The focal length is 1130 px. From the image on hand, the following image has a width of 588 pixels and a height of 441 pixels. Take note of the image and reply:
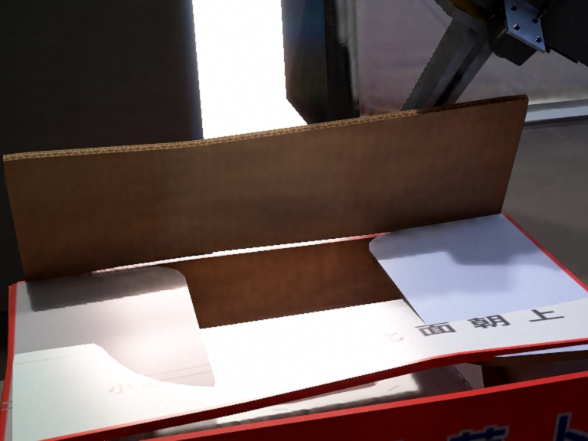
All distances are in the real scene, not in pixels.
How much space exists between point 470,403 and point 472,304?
0.098 m

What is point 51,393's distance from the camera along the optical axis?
0.547 m

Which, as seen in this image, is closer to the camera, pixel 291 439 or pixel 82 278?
pixel 291 439

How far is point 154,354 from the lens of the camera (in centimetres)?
58.0

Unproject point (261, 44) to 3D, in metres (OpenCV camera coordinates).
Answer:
(-0.057, -0.310, 1.997)

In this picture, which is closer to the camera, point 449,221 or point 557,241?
point 449,221

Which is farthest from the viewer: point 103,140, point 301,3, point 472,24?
point 301,3

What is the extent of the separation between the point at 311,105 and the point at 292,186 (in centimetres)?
76.3

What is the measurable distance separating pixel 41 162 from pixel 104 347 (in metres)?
0.110

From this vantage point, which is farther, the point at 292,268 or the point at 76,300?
the point at 292,268

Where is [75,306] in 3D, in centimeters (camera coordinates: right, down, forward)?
(-12.4, 4.9, 64.6)

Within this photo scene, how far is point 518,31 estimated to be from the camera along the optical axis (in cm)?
61.6

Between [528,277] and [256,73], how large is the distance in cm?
117.9

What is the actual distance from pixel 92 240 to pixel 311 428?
0.733 ft

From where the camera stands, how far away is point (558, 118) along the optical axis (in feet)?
4.738

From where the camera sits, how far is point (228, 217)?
2.263 feet

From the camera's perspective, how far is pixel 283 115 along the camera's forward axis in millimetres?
1528

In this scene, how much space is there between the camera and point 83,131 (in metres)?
0.790

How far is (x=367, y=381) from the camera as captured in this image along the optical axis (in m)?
0.536

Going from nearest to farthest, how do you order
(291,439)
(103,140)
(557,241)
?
(291,439) → (103,140) → (557,241)

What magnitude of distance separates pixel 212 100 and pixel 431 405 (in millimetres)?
1149

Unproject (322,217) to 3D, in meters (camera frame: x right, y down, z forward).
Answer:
(0.018, -0.002, 0.709)

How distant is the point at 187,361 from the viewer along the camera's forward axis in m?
0.569
